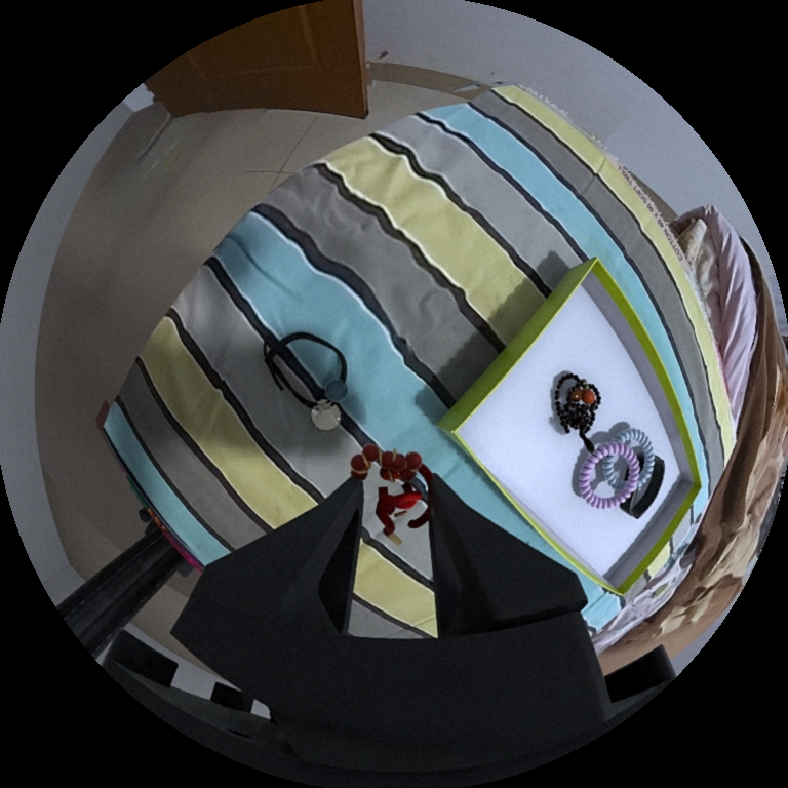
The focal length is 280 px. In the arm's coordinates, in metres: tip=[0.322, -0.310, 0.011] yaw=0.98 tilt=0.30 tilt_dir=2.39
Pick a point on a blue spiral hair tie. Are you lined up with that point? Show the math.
Blue spiral hair tie: at (644, 442)
Spot straight below the gripper: (393, 445)
Error right in the picture ≈ 0.201 m
Error up in the picture ≈ -0.005 m
Picture right, in the arm's axes = (cos(yaw), sin(yaw)) = (cos(0.98), sin(0.98)) = (0.557, 0.830)
Picture up, in the arm's axes = (-sin(yaw), cos(yaw)) = (-0.830, 0.557)
Move = error right * picture right + error up * picture up = 0.201 * (0.557, 0.830) + (-0.005) * (-0.830, 0.557) = (0.116, 0.164) m
Goal = tip + move = (0.322, -0.310) + (0.116, 0.164) = (0.438, -0.146) m
Distance to move = sqrt(0.116^2 + 0.164^2) = 0.201 m
Lined up (within 0.02 m)? 0.201 >= 0.02, so no
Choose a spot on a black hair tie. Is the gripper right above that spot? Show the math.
Black hair tie: at (338, 388)
Spot straight below the gripper: (393, 445)
Error right in the picture ≈ -0.032 m
Error up in the picture ≈ 0.037 m
Picture right, in the arm's axes = (cos(yaw), sin(yaw)) = (cos(0.98), sin(0.98)) = (0.557, 0.830)
Picture up, in the arm's axes = (-sin(yaw), cos(yaw)) = (-0.830, 0.557)
Move = error right * picture right + error up * picture up = -0.032 * (0.557, 0.830) + 0.037 * (-0.830, 0.557) = (-0.049, -0.006) m
Goal = tip + move = (0.322, -0.310) + (-0.049, -0.006) = (0.273, -0.316) m
Distance to move = sqrt((-0.049)^2 + (-0.006)^2) = 0.049 m
Lined up (within 0.02 m)? 0.049 >= 0.02, so no
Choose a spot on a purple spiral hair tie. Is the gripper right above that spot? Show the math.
Purple spiral hair tie: at (590, 460)
Spot straight below the gripper: (393, 445)
Error right in the picture ≈ 0.145 m
Error up in the picture ≈ -0.016 m
Picture right, in the arm's axes = (cos(yaw), sin(yaw)) = (cos(0.98), sin(0.98)) = (0.557, 0.830)
Picture up, in the arm's axes = (-sin(yaw), cos(yaw)) = (-0.830, 0.557)
Move = error right * picture right + error up * picture up = 0.145 * (0.557, 0.830) + (-0.016) * (-0.830, 0.557) = (0.094, 0.111) m
Goal = tip + move = (0.322, -0.310) + (0.094, 0.111) = (0.416, -0.199) m
Distance to move = sqrt(0.094^2 + 0.111^2) = 0.145 m
Lined up (within 0.02 m)? 0.145 >= 0.02, so no
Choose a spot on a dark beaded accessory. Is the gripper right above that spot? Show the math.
Dark beaded accessory: at (570, 419)
Spot straight below the gripper: (393, 445)
Error right in the picture ≈ 0.123 m
Error up in the picture ≈ 0.015 m
Picture right, in the arm's axes = (cos(yaw), sin(yaw)) = (cos(0.98), sin(0.98)) = (0.557, 0.830)
Picture up, in the arm's axes = (-sin(yaw), cos(yaw)) = (-0.830, 0.557)
Move = error right * picture right + error up * picture up = 0.123 * (0.557, 0.830) + 0.015 * (-0.830, 0.557) = (0.056, 0.110) m
Goal = tip + move = (0.322, -0.310) + (0.056, 0.110) = (0.378, -0.200) m
Distance to move = sqrt(0.056^2 + 0.110^2) = 0.123 m
Lined up (within 0.02 m)? 0.123 >= 0.02, so no
